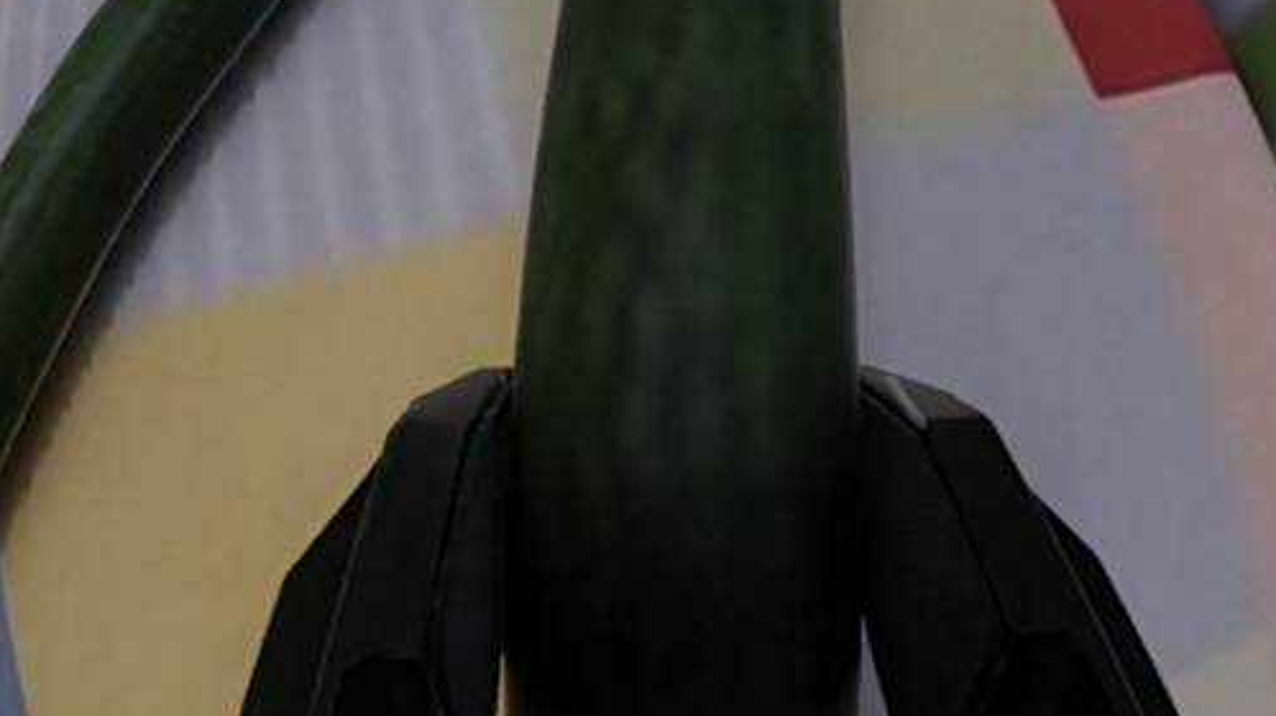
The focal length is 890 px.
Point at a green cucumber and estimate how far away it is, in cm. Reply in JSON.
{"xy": [730, 479], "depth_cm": 7.8}
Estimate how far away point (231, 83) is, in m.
0.19
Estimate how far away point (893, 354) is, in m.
0.18
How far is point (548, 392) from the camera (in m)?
0.09
